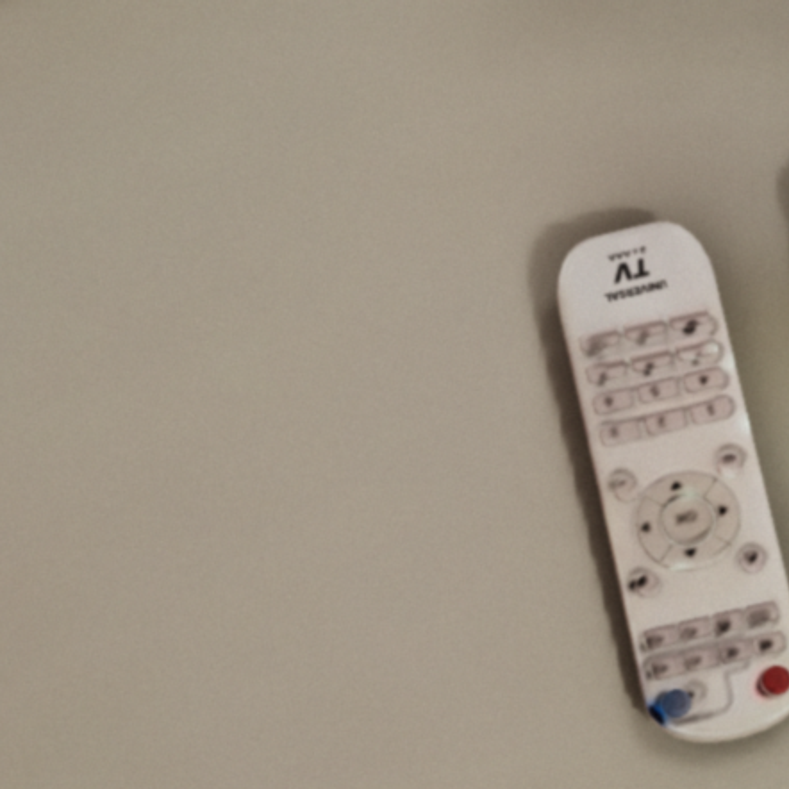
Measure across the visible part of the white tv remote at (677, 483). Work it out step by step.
True size: about 4.4 cm
Edges: (601, 502), (758, 465)
Size in the image = sqrt((758 - 601)^2 + (502 - 465)^2) = 161 px
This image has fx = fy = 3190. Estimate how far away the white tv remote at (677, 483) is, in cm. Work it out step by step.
Distance from the camera = focal length * true size / size in the image = 3190 * 4.4 / 161 = 87.2 cm
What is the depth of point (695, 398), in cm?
88.1
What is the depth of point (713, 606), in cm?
85.9
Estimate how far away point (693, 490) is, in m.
0.871
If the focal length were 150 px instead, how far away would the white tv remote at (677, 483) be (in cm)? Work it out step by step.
Distance from the camera = focal length * true size / size in the image = 150 * 4.4 / 161 = 4.1 cm
